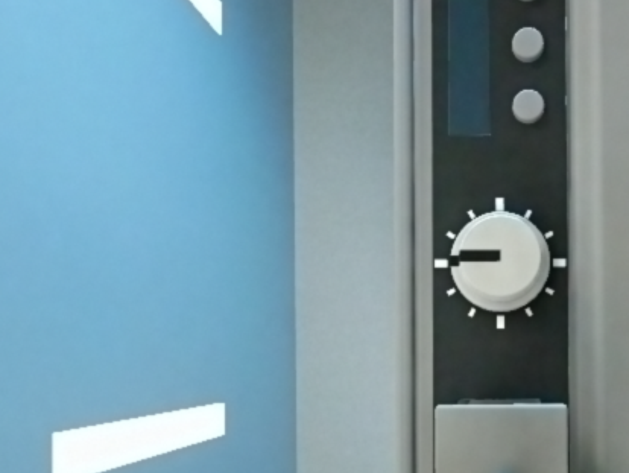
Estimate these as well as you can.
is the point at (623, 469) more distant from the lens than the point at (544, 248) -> no
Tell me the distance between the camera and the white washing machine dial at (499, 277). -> Roughly 21.8 centimeters from the viewpoint.
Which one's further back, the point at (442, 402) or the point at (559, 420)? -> It's the point at (442, 402).
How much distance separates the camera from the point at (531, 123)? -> It's about 24.9 centimeters away.
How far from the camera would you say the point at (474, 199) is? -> Maybe 25.0 centimeters.
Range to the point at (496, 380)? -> The camera is 22.4 centimeters from the point at (496, 380).
